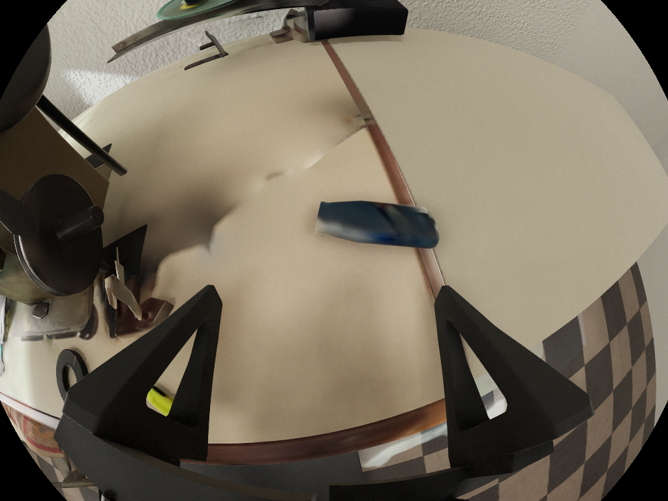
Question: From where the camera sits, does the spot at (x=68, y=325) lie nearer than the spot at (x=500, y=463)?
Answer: no

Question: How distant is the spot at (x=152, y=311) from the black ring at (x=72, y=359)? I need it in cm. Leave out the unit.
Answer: 10.8

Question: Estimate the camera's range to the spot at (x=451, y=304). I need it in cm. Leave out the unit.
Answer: 9.2

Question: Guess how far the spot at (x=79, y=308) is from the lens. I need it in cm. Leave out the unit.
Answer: 13.2

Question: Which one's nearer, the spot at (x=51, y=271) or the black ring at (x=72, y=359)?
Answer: spot at (x=51, y=271)

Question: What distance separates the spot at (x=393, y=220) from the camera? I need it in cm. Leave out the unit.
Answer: 14.5

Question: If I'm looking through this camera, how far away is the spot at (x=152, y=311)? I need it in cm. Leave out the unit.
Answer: 12.7

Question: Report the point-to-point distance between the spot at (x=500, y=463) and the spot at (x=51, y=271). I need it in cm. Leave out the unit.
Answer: 22.4

